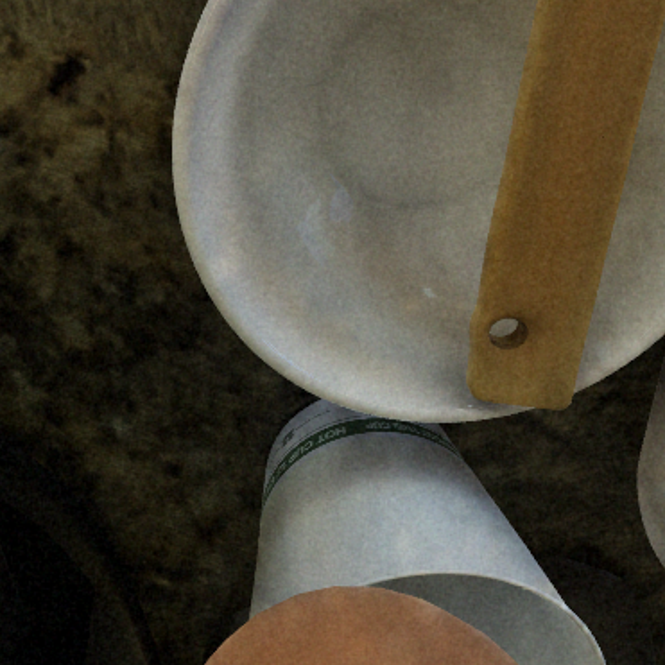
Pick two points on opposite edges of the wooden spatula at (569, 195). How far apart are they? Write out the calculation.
Physical span ≈ 2.6 cm
Edge pixels: (500, 178), (618, 207)
Span in the image = √((618 - 500)² + (207 - 178)²) = 122 px
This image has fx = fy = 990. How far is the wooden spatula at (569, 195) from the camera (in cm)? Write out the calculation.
Depth = focal length · physical span / span in the image = 990 · 2.6 / 122 = 21.1 cm
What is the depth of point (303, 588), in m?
0.220
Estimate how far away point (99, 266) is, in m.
0.286
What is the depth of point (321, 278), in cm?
25.8
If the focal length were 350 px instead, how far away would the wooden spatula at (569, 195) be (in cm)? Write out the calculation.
Depth = focal length · physical span / span in the image = 350 · 2.6 / 122 = 7.5 cm
